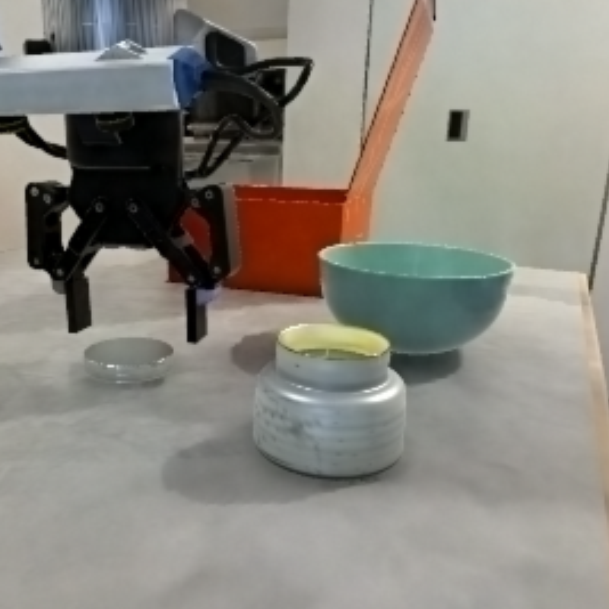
Looking through the camera, the mint green bowl at (420, 302) is about 43.5 cm away.
In camera coordinates, the orange box at (283, 226) has a depth of 64.8 cm.
The point at (226, 457) lies at a distance from the orange box at (283, 226) of about 36.8 cm.
Relative to the camera, the silver lid at (122, 352) sits at a depth of 42.3 cm.
Looking at the point at (53, 493) and the point at (423, 366), the camera sits closer to the point at (53, 493).
